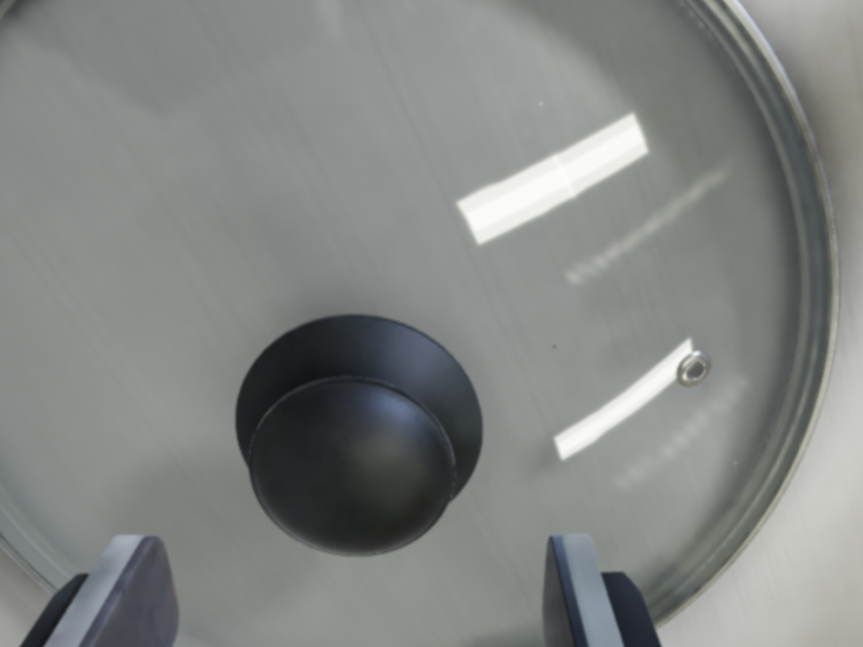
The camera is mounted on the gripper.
**Question:** which direction should the robot hand go, and how much, to face the glass lid seen at (431, 90) straight on
(in cm) Just the number. Count left and up as positive.
**Answer:** -1, 7

**Question:** With 2.7 centimetres more along my pointing direction, would I still be short of the glass lid seen at (431, 90)? Answer yes or no.
**Answer:** Yes

